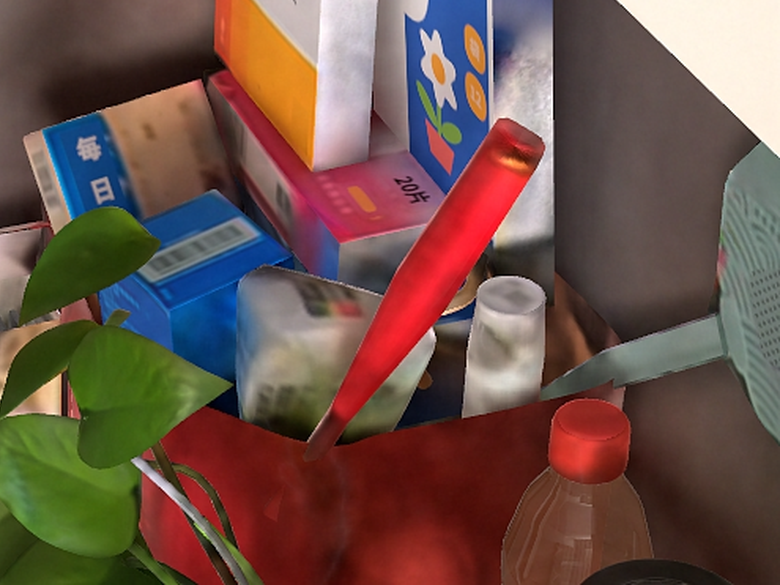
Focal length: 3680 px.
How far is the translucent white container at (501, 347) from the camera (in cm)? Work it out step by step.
Actual size: about 2.8 cm
Edges: (468, 345), (545, 351)
Size in the image = sqrt((545 - 468)^2 + (351 - 345)^2) = 77 px
Depth = focal length * actual size / size in the image = 3680 * 2.8 / 77 = 133.8 cm
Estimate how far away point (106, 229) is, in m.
1.26
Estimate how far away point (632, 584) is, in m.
1.30
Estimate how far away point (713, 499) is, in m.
1.33
